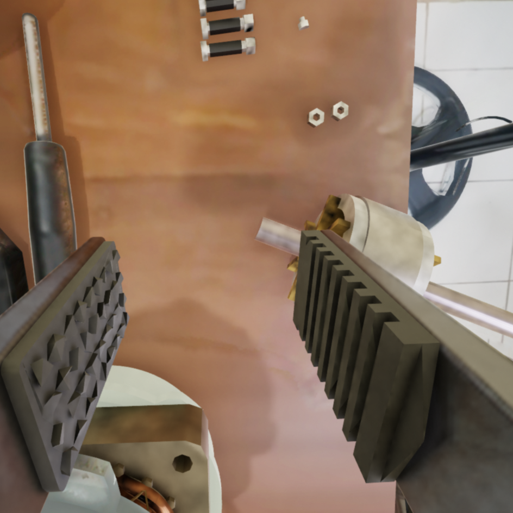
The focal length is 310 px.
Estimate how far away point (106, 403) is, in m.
0.148
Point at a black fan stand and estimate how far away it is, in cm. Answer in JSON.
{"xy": [461, 145], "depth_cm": 56.0}
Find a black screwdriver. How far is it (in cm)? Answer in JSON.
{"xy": [48, 219], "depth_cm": 13.1}
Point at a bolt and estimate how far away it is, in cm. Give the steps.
Pixel: (246, 47)
Edges: (201, 51), (255, 44)
Size in the image = sqrt((255 - 201)**2 + (51 - 44)**2) = 54 px
Real size ~ 2.4 cm
Depth = focal length * real size / size in the image = 310 * 2.4 / 54 = 13.8 cm
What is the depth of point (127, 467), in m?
0.106
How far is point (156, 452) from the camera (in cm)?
10.5
